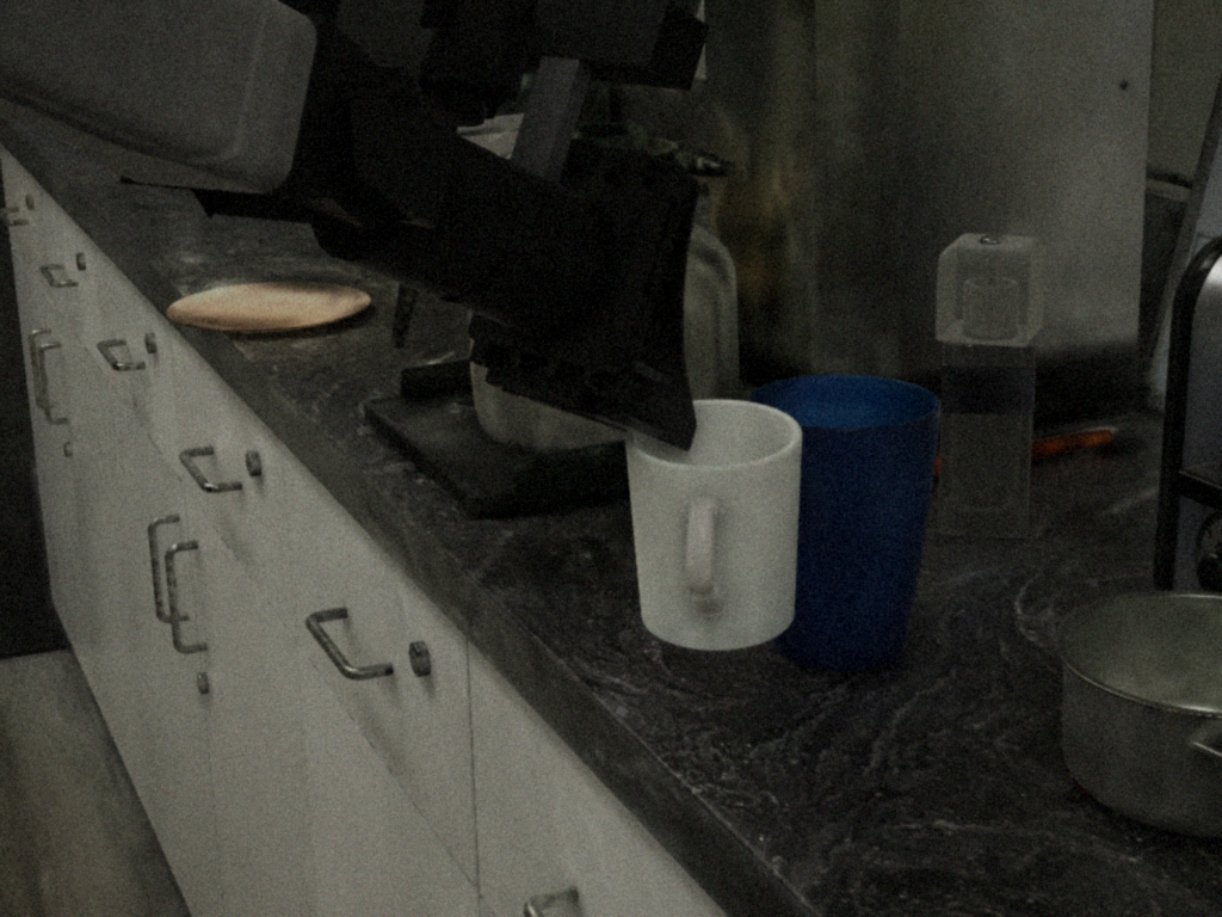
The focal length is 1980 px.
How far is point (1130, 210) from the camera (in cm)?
120.7
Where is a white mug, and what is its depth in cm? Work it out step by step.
Position in the image: (728, 546)
Edge pixels: (713, 400), (713, 650)
Span in pixels = 650 − 400 = 250 px
Actual span ≈ 10.6 cm
Distance = focal length × actual span / span in pixels = 1980 × 10.6 / 250 = 84.0 cm
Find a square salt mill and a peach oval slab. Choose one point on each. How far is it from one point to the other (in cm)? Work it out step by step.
Square salt mill: pixel (977, 405), depth ≈ 102.6 cm
Peach oval slab: pixel (316, 309), depth ≈ 154.8 cm
Difference in the image plane ≈ 42.8 cm
Depth difference = 154.8 − 102.6 = 52.2 cm
Straight-line distance = √(difference in the image plane² + depth difference²) = √(42.8² + 52.2²) = 67.5 cm
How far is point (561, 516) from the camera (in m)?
1.095
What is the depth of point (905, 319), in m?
1.164
